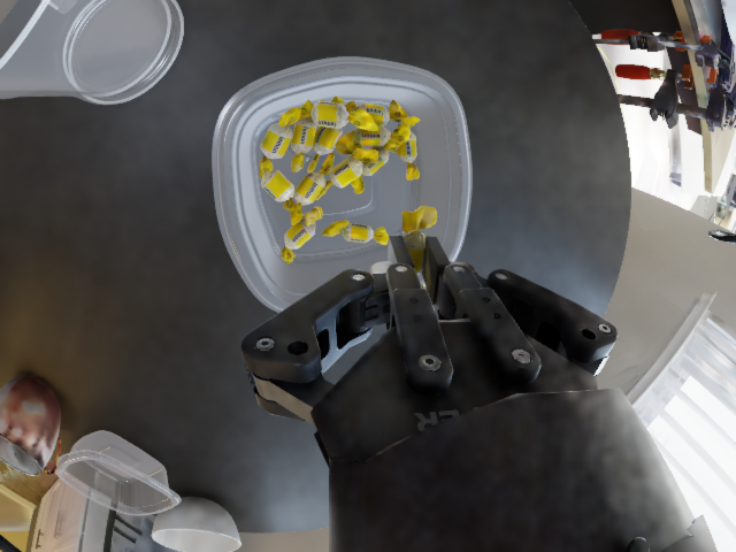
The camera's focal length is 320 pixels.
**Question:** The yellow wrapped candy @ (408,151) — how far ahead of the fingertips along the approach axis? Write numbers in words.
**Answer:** nine centimetres

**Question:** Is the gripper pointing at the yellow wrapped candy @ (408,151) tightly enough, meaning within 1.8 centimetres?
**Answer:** no

